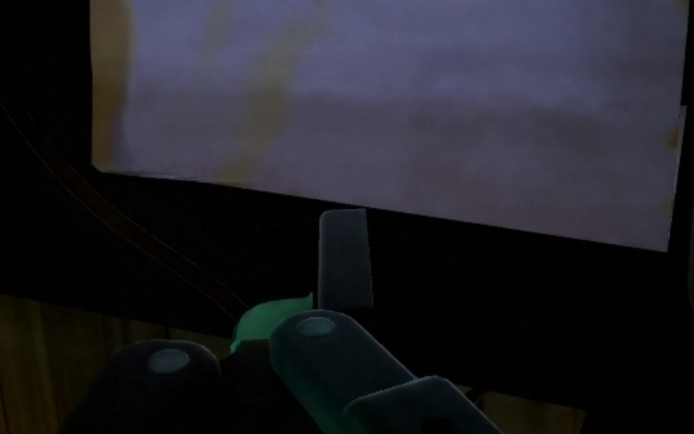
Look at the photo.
the surface at (218, 158) → the surface at (159, 48) length ... 4.0 centimeters
the surface at (296, 290) / the surface at (399, 271) distance ... 4.0 centimeters
front-most of the surface at (585, 211), the surface at (296, 290) ... the surface at (585, 211)
